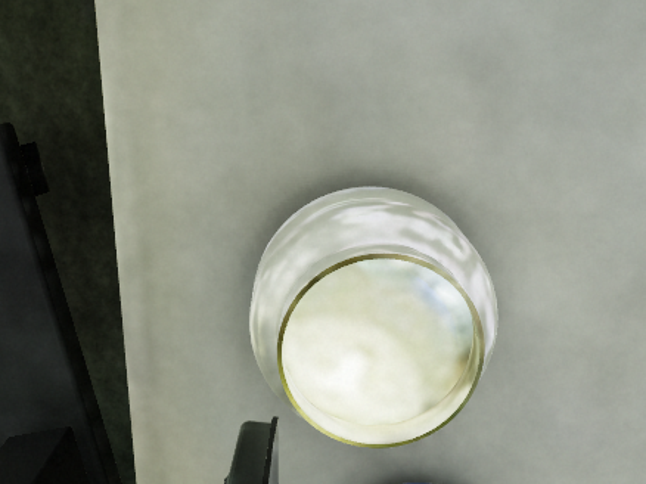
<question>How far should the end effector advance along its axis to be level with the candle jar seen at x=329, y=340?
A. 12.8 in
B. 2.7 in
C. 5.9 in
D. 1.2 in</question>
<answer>B.</answer>
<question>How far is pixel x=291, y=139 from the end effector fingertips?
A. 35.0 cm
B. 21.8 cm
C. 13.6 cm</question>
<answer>C.</answer>
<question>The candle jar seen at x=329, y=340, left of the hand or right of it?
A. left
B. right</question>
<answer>A.</answer>
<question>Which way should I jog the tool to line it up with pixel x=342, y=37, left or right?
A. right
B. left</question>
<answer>B.</answer>
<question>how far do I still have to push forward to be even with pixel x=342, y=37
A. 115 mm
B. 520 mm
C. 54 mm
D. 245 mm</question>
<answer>A.</answer>
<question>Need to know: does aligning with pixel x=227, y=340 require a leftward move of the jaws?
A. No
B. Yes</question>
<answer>B.</answer>
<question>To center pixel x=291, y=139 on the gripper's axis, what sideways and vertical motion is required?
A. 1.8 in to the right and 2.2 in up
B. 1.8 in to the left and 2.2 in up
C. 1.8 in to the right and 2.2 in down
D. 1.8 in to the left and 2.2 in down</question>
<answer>B.</answer>
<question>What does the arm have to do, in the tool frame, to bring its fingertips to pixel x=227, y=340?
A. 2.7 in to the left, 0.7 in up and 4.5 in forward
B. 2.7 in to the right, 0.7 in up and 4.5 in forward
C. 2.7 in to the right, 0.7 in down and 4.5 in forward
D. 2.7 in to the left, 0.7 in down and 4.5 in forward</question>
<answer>D.</answer>
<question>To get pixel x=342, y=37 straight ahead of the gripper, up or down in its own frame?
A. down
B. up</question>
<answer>B.</answer>
